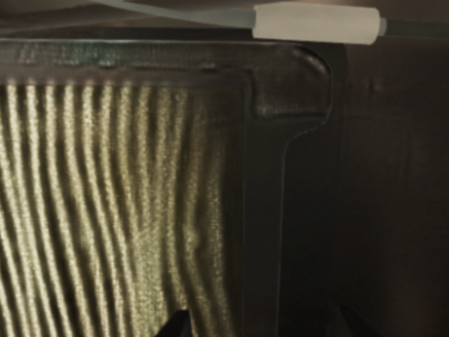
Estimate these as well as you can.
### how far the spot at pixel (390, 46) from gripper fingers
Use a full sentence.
Measured from the fingertips, the spot at pixel (390, 46) is 0.076 m away.

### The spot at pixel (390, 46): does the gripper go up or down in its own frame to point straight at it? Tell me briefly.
Shift up.

